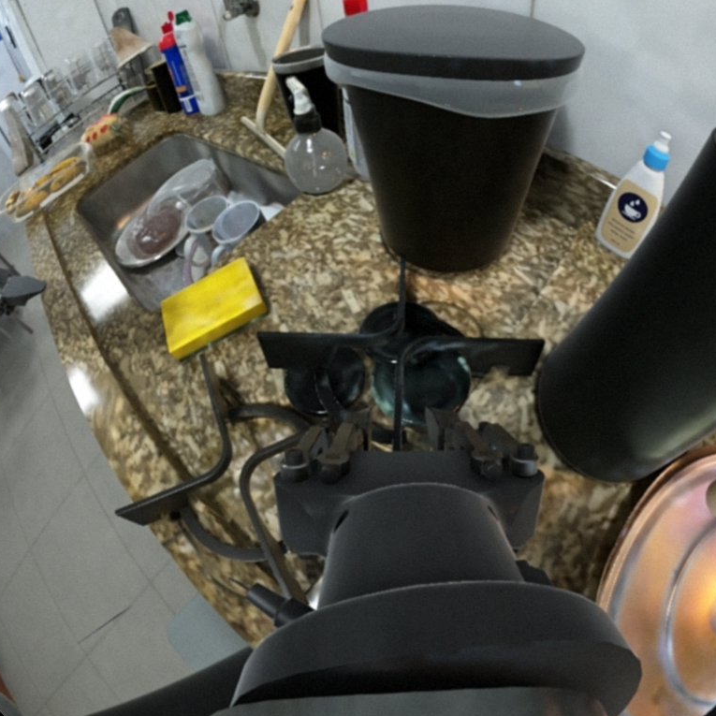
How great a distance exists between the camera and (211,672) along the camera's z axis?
40.5cm

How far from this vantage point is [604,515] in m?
0.23

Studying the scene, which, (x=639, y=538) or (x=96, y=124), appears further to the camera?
(x=96, y=124)

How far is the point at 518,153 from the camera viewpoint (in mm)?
234

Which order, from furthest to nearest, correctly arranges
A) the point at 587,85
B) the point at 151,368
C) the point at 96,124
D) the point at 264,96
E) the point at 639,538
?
the point at 96,124
the point at 264,96
the point at 151,368
the point at 587,85
the point at 639,538

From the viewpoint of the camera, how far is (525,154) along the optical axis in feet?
0.79

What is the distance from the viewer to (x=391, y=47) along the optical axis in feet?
0.56

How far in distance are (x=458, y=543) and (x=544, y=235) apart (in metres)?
0.43

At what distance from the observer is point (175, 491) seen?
0.25m

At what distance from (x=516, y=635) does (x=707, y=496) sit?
20.5 centimetres

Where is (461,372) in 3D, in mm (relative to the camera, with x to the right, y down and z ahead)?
(92, 14, 323)

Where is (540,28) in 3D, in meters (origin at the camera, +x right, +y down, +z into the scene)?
(0.144, -0.270, 0.193)

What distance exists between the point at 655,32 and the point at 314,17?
48.1 cm

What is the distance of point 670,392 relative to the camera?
0.14 m

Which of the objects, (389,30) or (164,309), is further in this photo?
(164,309)

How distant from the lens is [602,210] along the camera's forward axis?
0.34 metres

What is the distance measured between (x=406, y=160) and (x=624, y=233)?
0.834ft
